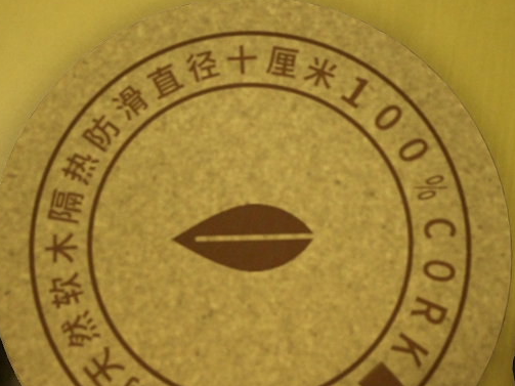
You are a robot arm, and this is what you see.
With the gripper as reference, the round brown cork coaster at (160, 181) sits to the left.
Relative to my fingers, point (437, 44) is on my right.
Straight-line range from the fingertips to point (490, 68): 7.5 cm.
